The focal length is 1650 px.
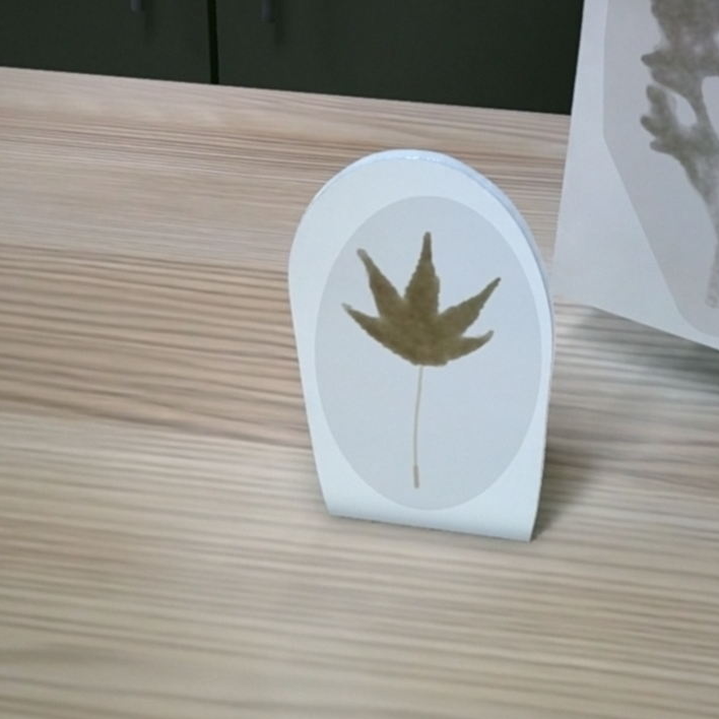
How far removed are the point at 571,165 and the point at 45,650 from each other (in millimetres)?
173

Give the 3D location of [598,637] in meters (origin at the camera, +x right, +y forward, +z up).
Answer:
(0.051, 0.354, -0.059)

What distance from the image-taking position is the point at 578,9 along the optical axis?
46.29 inches

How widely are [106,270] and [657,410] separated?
0.16 metres

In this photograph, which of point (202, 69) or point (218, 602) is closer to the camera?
point (218, 602)

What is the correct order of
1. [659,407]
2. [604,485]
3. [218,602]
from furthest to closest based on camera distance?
[659,407], [604,485], [218,602]

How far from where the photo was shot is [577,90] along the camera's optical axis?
400mm

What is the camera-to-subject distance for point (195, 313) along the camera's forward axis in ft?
1.51

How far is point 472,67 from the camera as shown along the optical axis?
1.22m

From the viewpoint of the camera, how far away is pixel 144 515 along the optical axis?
1.267 ft

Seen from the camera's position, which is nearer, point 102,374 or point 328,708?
point 328,708

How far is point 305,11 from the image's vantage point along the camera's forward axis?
1.22 metres

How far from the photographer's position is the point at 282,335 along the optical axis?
0.45m

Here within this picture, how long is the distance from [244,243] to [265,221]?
0.01 meters

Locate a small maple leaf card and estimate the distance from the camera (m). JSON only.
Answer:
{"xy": [452, 443], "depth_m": 0.369}

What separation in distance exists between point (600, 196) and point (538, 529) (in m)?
0.09

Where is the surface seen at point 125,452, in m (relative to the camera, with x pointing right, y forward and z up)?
(-0.058, 0.406, -0.023)

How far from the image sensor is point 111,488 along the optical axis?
15.52 inches
